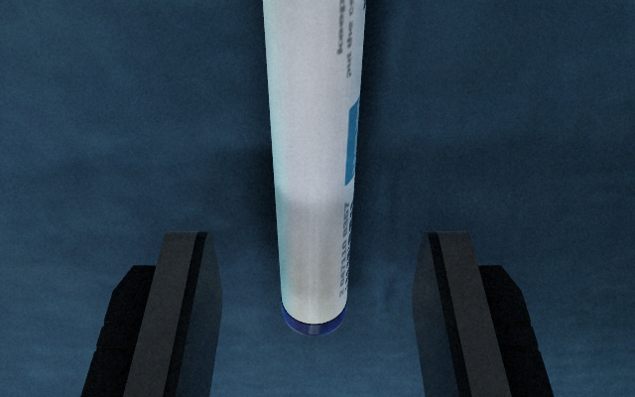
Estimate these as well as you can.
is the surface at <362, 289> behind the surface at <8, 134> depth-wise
Yes
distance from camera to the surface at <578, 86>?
Approximately 103 millimeters
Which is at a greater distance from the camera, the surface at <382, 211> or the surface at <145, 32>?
The surface at <382, 211>
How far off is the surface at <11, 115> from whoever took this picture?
Approximately 108 millimeters
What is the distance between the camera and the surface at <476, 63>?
Approximately 100 millimeters
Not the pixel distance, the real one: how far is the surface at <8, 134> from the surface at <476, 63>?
Approximately 83 millimeters
